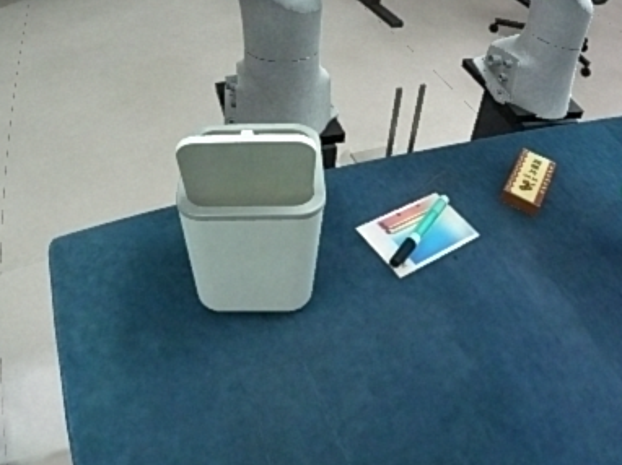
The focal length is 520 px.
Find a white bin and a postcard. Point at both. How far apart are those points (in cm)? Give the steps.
White bin: at (254, 228), depth ≈ 47.8 cm
Postcard: at (443, 230), depth ≈ 66.9 cm
Difference across the image ≈ 24.9 cm
Depth difference = 66.9 − 47.8 = 19.1 cm
Distance = √(difference across the image² + depth difference²) = √(24.9² + 19.1²) = 31.4 cm
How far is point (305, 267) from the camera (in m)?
0.53
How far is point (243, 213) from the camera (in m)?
0.46
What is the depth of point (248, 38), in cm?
66.2
